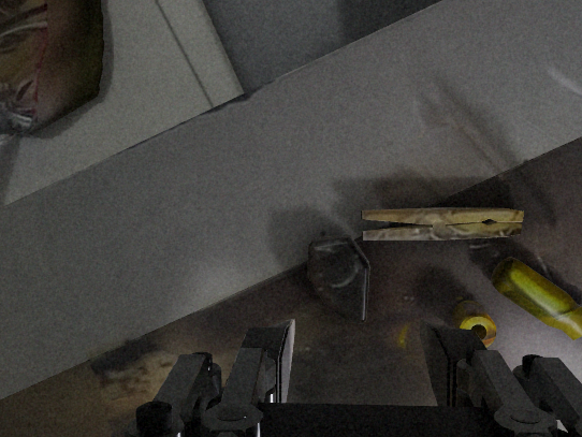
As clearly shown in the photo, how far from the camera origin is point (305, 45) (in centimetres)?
79.9

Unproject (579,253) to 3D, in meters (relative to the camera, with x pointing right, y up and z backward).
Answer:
(0.140, -0.016, -0.318)

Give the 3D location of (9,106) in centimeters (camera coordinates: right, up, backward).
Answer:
(-42.7, 17.4, -105.2)

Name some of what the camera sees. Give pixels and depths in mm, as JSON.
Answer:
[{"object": "dark grey angular block", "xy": [343, 263], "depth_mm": 314}, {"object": "wooden clothespin", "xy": [470, 221], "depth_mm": 308}]

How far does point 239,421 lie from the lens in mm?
121

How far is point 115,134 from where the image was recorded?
109.4 cm

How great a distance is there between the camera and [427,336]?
0.694 feet

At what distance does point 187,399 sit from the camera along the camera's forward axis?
133 millimetres

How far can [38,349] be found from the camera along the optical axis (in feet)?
1.137

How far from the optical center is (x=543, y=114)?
0.309 m

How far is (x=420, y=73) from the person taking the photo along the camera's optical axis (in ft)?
1.016

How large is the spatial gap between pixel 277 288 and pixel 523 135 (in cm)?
13.9
